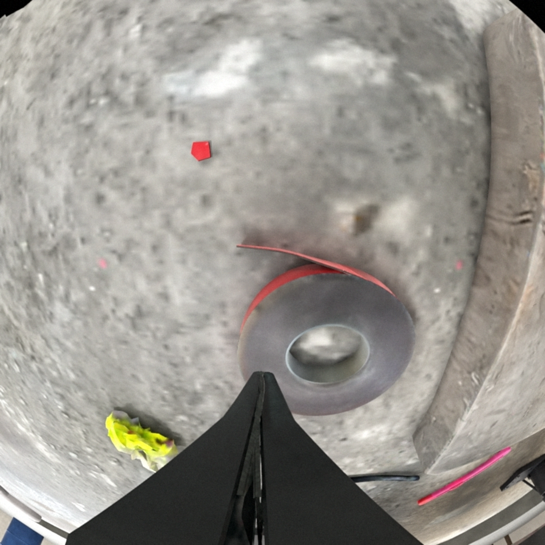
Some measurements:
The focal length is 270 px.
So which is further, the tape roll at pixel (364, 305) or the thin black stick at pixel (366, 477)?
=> The thin black stick.
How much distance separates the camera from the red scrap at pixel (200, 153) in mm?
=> 106 millimeters.
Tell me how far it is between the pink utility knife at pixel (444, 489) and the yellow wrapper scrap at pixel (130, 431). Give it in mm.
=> 359 millimeters.
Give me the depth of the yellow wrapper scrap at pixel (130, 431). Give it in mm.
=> 154 millimeters.
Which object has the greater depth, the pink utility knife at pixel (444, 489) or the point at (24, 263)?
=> The pink utility knife at pixel (444, 489).
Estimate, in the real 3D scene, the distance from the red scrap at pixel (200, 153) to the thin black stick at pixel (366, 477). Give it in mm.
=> 275 millimeters.
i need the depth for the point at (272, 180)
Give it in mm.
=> 112 millimeters.
